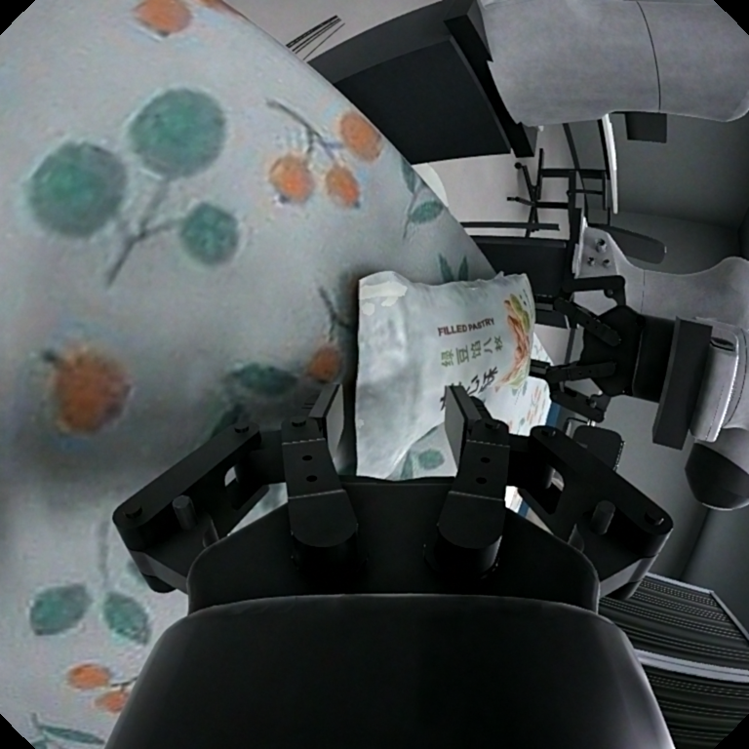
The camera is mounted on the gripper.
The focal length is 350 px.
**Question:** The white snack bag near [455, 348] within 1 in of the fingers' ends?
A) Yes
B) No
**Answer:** B

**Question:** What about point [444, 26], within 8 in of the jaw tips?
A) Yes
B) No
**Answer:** B

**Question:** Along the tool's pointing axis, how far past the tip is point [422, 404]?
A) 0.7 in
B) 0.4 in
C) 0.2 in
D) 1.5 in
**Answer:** D

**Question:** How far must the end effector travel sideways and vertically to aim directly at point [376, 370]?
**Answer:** Left by 0.3 in; up by 0.4 in.

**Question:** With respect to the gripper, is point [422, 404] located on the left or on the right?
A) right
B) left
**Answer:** A

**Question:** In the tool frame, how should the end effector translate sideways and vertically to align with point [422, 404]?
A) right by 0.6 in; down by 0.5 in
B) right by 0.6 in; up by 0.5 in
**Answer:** A

